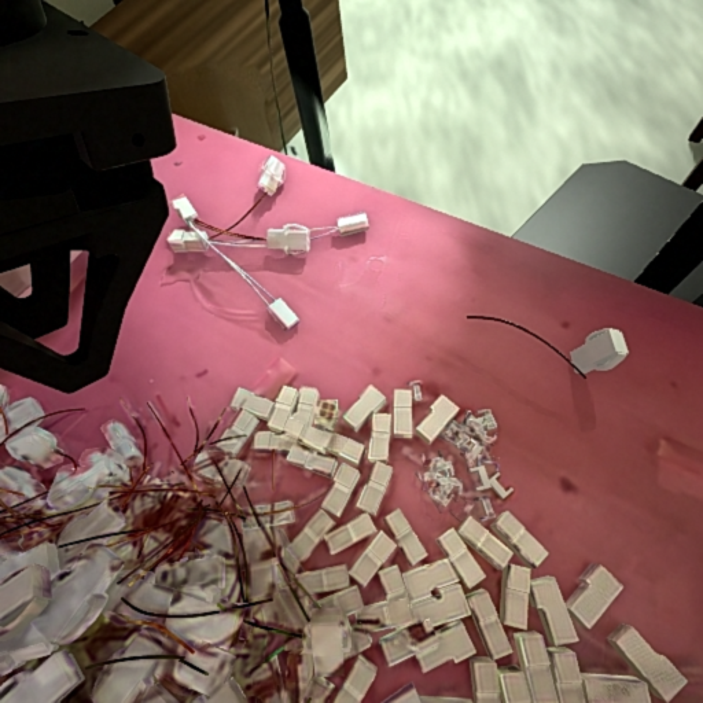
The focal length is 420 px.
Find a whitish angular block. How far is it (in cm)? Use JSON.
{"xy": [77, 596], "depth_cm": 14.8}
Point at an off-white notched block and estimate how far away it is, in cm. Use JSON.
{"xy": [585, 600], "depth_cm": 18.0}
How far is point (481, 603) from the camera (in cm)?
18.2
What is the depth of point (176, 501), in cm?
21.2
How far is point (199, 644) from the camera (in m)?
0.158
